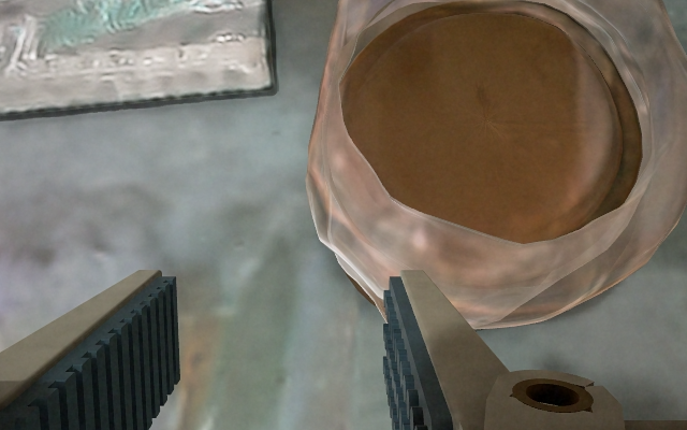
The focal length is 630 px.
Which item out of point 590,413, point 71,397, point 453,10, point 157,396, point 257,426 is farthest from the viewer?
point 257,426

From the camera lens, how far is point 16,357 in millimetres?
70

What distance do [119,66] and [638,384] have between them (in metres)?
0.286

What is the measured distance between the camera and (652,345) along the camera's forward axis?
0.281 m

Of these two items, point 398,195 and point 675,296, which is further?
point 675,296

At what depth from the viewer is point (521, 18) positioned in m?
0.207

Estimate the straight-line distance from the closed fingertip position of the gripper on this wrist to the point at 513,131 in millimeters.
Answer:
115

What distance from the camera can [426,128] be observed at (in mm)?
198

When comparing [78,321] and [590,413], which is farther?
[78,321]

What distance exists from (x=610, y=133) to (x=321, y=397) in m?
0.161

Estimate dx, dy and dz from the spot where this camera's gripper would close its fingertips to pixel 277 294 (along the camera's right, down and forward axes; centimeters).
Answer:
(-1.9, 1.6, 17.6)

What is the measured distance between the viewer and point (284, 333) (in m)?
0.283

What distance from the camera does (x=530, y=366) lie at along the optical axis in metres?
0.278

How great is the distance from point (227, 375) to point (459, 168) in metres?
0.148

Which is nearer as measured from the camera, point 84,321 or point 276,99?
point 84,321

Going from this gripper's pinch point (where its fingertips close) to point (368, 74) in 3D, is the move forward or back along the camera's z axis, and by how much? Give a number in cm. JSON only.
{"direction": "forward", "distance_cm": 10.0}

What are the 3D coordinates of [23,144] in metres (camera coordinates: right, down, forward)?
(-0.158, -0.035, 0.310)

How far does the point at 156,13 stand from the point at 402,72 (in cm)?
17.5

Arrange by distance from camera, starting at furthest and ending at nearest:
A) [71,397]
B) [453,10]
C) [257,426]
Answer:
[257,426] > [453,10] > [71,397]

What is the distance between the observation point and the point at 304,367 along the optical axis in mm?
278

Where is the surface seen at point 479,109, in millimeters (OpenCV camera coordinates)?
(43, -33, 199)

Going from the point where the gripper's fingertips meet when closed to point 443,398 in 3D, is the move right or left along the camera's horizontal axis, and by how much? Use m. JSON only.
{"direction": "right", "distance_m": 0.021}

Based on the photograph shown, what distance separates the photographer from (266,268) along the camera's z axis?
0.957 ft

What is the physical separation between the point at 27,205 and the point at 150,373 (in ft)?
0.786

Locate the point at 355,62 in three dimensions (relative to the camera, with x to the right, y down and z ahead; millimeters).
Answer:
(4, -53, 218)

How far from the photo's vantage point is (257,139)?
311 mm

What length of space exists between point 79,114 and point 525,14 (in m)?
0.220
